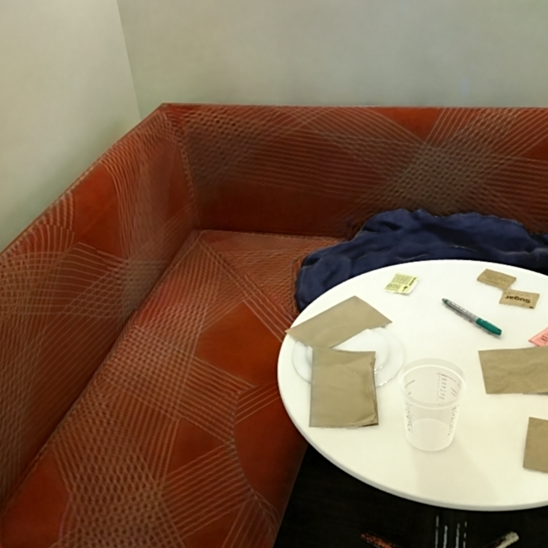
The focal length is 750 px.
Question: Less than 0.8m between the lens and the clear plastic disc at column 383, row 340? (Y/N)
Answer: N.

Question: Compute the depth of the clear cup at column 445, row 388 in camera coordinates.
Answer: ~1.1m.

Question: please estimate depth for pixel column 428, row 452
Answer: ~1.1m.

